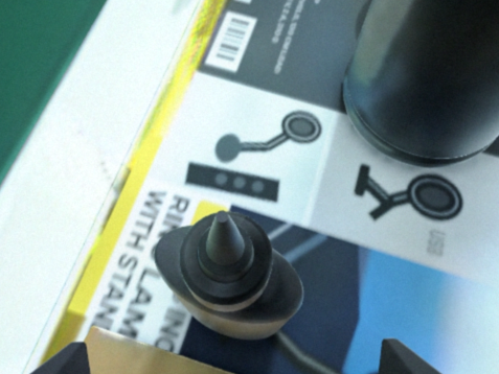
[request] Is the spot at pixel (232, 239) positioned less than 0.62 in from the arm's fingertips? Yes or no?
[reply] no
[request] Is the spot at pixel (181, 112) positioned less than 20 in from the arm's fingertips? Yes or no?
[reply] yes
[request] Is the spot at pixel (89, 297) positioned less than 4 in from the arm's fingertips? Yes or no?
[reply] no
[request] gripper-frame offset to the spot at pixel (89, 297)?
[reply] 2.8 in left, then 2.9 in down, then 4.6 in forward
